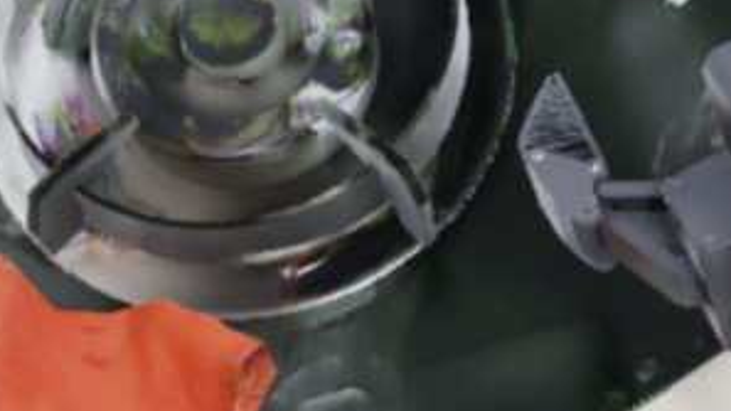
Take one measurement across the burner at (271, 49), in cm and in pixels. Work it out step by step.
Real size ≈ 12.0 cm
Opposite edges: (91, 49), (379, 49)
Size in the image = 379 - 91 = 288 px
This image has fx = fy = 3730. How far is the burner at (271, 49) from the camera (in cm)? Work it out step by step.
Distance = focal length · real size / size in the image = 3730 · 12.0 / 288 = 155.4 cm
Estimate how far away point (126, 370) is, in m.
1.50
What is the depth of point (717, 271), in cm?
131.9
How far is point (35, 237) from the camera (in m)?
1.51
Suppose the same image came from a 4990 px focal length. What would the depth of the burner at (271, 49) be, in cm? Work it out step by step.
Distance = focal length · real size / size in the image = 4990 · 12.0 / 288 = 207.9 cm
